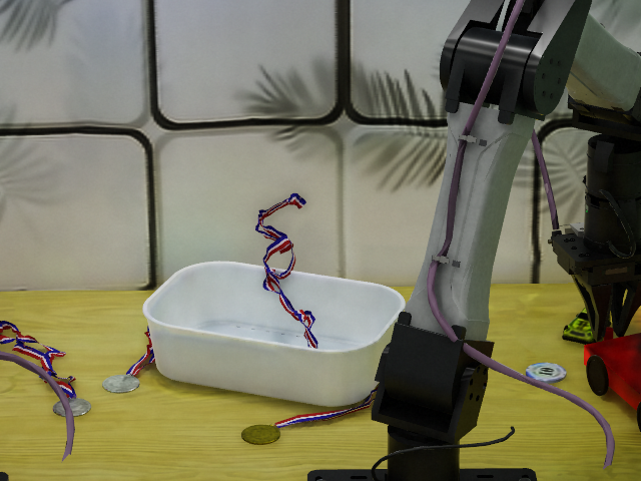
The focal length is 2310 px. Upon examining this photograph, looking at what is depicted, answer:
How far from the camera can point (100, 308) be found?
2413 mm

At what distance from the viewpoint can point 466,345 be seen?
6.324 feet

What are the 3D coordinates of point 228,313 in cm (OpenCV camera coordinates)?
(-9.4, 7.5, 236.9)

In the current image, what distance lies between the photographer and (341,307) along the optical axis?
7.618 ft

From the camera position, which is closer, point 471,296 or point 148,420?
point 471,296

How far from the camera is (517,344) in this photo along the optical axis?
2.328m

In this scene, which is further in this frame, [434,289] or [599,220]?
[599,220]

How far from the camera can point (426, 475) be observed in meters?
1.954

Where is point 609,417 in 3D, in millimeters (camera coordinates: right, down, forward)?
(273, 167, 2183)

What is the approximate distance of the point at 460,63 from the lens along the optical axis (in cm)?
194.3

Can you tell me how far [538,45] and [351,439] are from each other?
44.3cm

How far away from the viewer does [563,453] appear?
2.120 metres

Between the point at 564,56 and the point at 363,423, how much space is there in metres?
0.433

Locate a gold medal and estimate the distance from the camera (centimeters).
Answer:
(269, 434), 215.2 centimeters

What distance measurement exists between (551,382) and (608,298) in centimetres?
10.0

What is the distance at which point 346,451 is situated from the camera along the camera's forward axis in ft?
6.976

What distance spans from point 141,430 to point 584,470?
41.5cm
